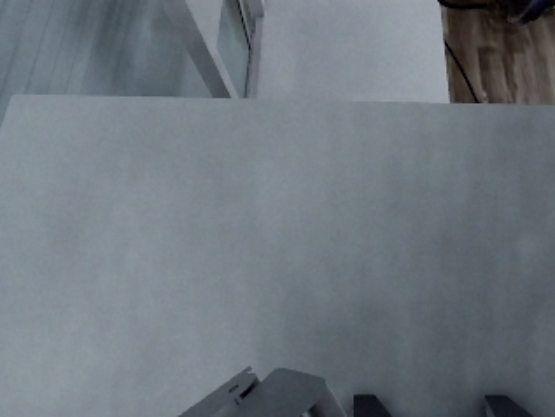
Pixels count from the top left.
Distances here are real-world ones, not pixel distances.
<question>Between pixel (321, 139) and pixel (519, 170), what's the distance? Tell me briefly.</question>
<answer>They're about 16.7 cm apart.</answer>
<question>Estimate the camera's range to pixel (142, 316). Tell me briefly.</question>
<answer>About 26.2 cm from the camera.</answer>
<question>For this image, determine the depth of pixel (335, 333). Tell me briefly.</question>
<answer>Estimated at 23.3 cm.</answer>
